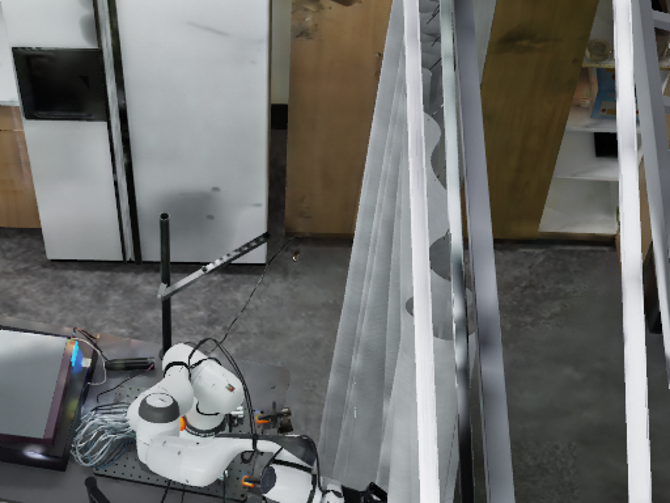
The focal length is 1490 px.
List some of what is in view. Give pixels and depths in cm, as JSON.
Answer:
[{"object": "black box", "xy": [56, 452], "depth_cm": 426.6}, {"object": "dark olive-green cylinder", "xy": [127, 364], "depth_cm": 451.3}]

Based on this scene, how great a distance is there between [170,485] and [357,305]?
762 millimetres

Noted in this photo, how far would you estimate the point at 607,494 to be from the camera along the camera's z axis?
17.801ft

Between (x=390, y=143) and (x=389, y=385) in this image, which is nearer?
(x=390, y=143)

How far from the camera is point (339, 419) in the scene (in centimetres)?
502.7

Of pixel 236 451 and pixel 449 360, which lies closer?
pixel 449 360

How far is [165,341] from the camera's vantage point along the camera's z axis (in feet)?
14.73

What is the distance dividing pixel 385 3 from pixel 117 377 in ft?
4.89

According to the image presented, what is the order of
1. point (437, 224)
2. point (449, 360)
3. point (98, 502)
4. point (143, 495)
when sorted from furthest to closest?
point (143, 495) → point (98, 502) → point (437, 224) → point (449, 360)

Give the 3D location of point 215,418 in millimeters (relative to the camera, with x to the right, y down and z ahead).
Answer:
(-337, 469, 4197)

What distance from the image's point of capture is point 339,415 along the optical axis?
5.00 m

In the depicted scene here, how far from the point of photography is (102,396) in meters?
4.49

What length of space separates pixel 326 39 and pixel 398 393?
211.4 cm

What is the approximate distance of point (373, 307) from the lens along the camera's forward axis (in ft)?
13.68

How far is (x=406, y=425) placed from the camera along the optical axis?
3231 millimetres

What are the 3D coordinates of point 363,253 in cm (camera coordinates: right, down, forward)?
(8.0, 0.6, 425.6)

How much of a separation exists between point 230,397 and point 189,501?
44.3 centimetres

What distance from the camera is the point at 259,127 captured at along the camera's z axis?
5.17 metres
